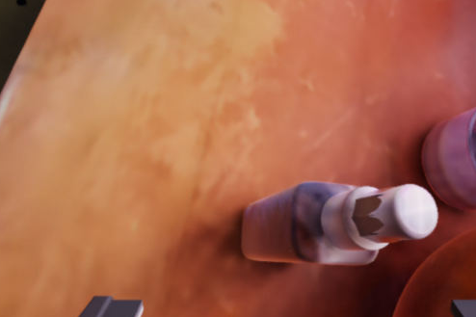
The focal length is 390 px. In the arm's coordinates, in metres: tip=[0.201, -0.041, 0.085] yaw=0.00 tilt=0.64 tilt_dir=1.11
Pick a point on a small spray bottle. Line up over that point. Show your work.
Small spray bottle: pixel (264, 220)
Going straight down, the gripper lands at: (207, 276)
Offset right in the image ≈ 0.020 m
Offset up in the image ≈ 0.030 m
Image right, in the arm's axes = (cos(yaw), sin(yaw)) = (cos(0.00), sin(0.00)) = (1.000, 0.000)
Image up, in the arm's axes = (-sin(yaw), cos(yaw)) = (0.000, 1.000)
Move = offset right × image right + offset up × image up = 0.020 × (1.000, 0.000) + 0.030 × (0.000, 1.000) = (0.020, 0.030) m
Goal = tip + move = (0.201, -0.041) + (0.020, 0.030) = (0.221, -0.011) m
Length of the move = √(0.020² + 0.030²) = 0.036 m
Lined up before the move (within 0.02 m)? 0.036 ≥ 0.02, so no
